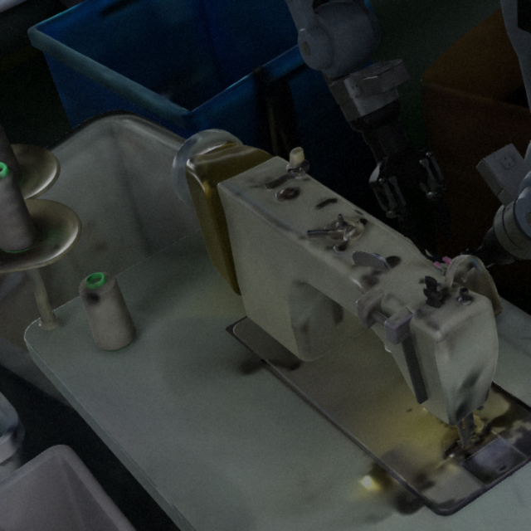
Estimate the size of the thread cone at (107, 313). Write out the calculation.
Physical size ≈ 11.5 cm
Endpoints: (94, 273), (120, 350)
Size in pixels = √((120 − 94)² + (350 − 273)²) = 81 px
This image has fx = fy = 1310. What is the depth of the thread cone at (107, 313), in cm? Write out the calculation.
Depth = focal length × physical size ÷ size in pixels = 1310 × 11.5 ÷ 81 = 186.0 cm
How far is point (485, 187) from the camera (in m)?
2.79
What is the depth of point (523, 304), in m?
2.88
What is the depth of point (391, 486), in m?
1.51
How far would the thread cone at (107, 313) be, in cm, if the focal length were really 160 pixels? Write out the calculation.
Depth = focal length × physical size ÷ size in pixels = 160 × 11.5 ÷ 81 = 22.7 cm
